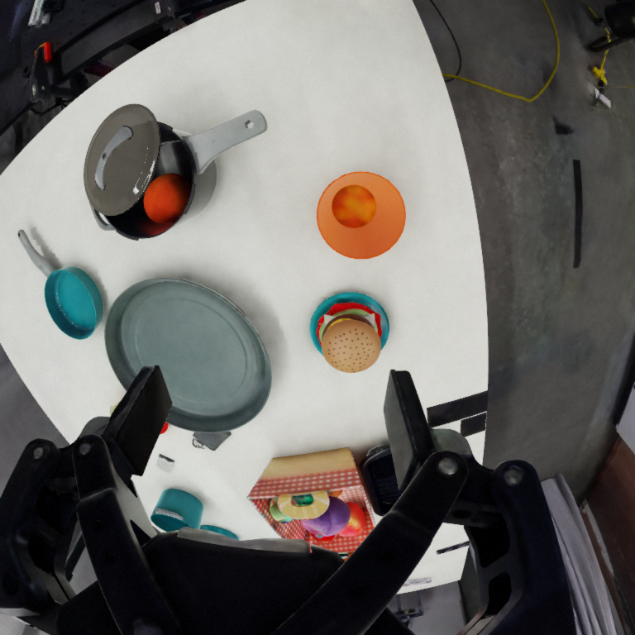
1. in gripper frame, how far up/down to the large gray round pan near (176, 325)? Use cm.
down by 12.7 cm
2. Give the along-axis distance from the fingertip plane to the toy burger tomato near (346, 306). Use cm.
21.9 cm
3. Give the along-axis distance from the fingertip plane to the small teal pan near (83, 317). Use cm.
24.6 cm
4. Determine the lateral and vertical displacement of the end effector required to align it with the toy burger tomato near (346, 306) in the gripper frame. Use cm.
right by 5.1 cm, then down by 9.1 cm
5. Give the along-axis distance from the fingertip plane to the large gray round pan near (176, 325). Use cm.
23.5 cm
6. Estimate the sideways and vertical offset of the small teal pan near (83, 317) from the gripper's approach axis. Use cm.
left by 35.0 cm, then down by 12.1 cm
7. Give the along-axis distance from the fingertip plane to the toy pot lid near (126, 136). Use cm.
16.8 cm
